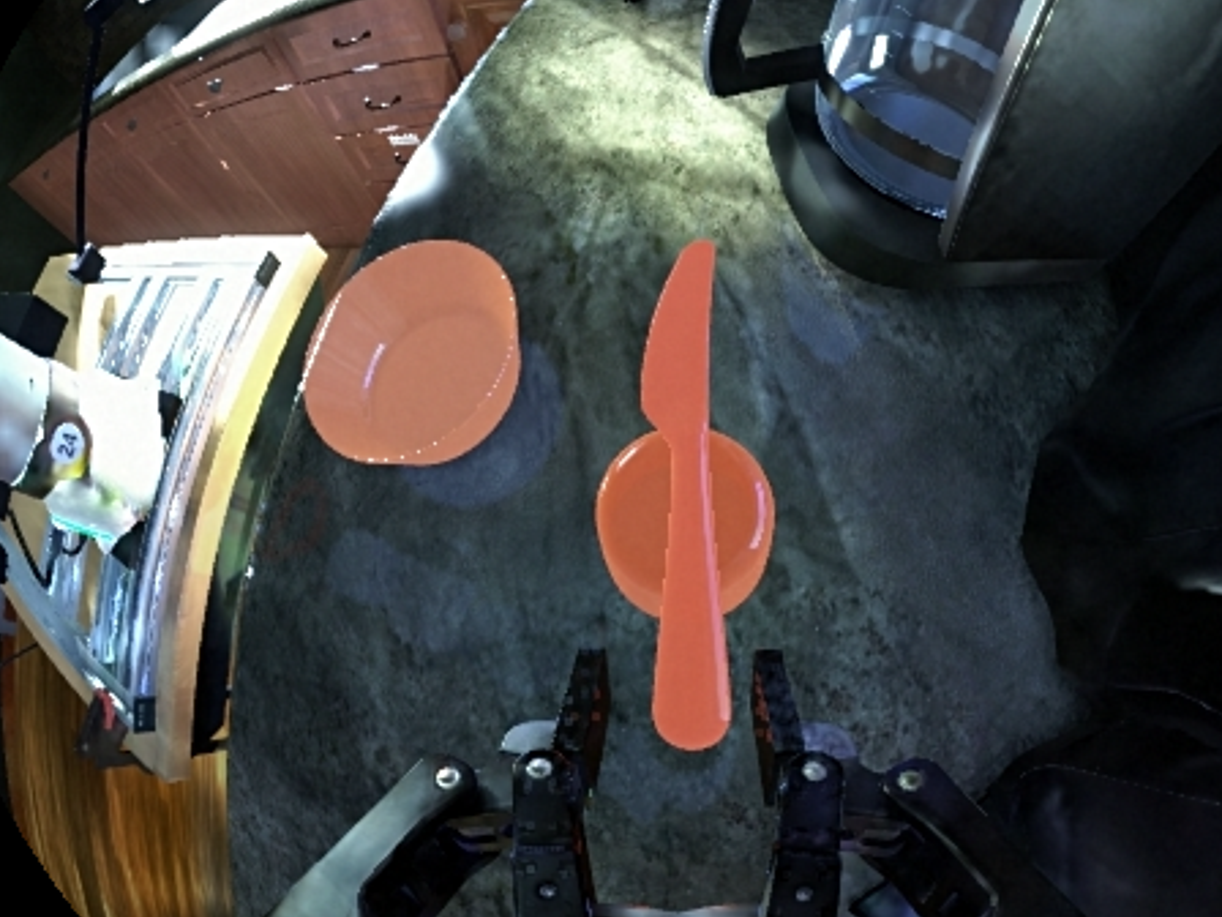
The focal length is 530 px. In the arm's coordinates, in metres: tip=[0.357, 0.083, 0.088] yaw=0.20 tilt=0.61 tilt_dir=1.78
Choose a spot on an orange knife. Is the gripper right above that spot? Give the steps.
Orange knife: pixel (691, 582)
Where the gripper would land: (679, 671)
Offset right in the picture ≈ 0.003 m
Offset up in the picture ≈ 0.026 m
Picture right, in the arm's axes = (cos(yaw), sin(yaw)) = (cos(0.20), sin(0.20)) = (0.980, 0.199)
Picture up, in the arm's axes = (-sin(yaw), cos(yaw)) = (-0.199, 0.980)
Move = offset right × picture right + offset up × picture up = 0.003 × (0.980, 0.199) + 0.026 × (-0.199, 0.980) = (-0.002, 0.026) m
Target = tip + move = (0.357, 0.083) + (-0.002, 0.026) = (0.355, 0.109) m
Length of the move = √((-0.002)² + 0.026²) = 0.026 m
Lined up (within 0.02 m)? 0.026 ≥ 0.02, so no
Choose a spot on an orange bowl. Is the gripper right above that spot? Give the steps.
Orange bowl: pixel (413, 350)
Where the gripper would land: (679, 671)
Offset right in the picture ≈ -0.154 m
Offset up in the picture ≈ 0.152 m
Picture right, in the arm's axes = (cos(yaw), sin(yaw)) = (cos(0.20), sin(0.20)) = (0.980, 0.199)
Picture up, in the arm's axes = (-sin(yaw), cos(yaw)) = (-0.199, 0.980)
Move = offset right × picture right + offset up × picture up = -0.154 × (0.980, 0.199) + 0.152 × (-0.199, 0.980) = (-0.181, 0.118) m
Target = tip + move = (0.357, 0.083) + (-0.181, 0.118) = (0.176, 0.201) m
Length of the move = √((-0.181)² + 0.118²) = 0.216 m
Lined up (within 0.02 m)? 0.216 ≥ 0.02, so no
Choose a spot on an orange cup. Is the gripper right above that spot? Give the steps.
Orange cup: pixel (623, 506)
Where the gripper would land: (679, 671)
Offset right in the picture ≈ -0.017 m
Offset up in the picture ≈ 0.050 m
Picture right, in the arm's axes = (cos(yaw), sin(yaw)) = (cos(0.20), sin(0.20)) = (0.980, 0.199)
Picture up, in the arm's axes = (-sin(yaw), cos(yaw)) = (-0.199, 0.980)
Move = offset right × picture right + offset up × picture up = -0.017 × (0.980, 0.199) + 0.050 × (-0.199, 0.980) = (-0.027, 0.046) m
Target = tip + move = (0.357, 0.083) + (-0.027, 0.046) = (0.330, 0.129) m
Length of the move = √((-0.027)² + 0.046²) = 0.053 m
Lined up (within 0.02 m)? 0.053 ≥ 0.02, so no
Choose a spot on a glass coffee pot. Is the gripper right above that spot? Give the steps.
Glass coffee pot: pixel (926, 66)
Where the gripper would land: (679, 671)
Offset right in the picture ≈ 0.110 m
Offset up in the picture ≈ 0.232 m
Picture right, in the arm's axes = (cos(yaw), sin(yaw)) = (cos(0.20), sin(0.20)) = (0.980, 0.199)
Picture up, in the arm's axes = (-sin(yaw), cos(yaw)) = (-0.199, 0.980)
Move = offset right × picture right + offset up × picture up = 0.110 × (0.980, 0.199) + 0.232 × (-0.199, 0.980) = (0.062, 0.249) m
Target = tip + move = (0.357, 0.083) + (0.062, 0.249) = (0.419, 0.332) m
Length of the move = √(0.062² + 0.249²) = 0.257 m
Lined up (within 0.02 m)? 0.257 ≥ 0.02, so no
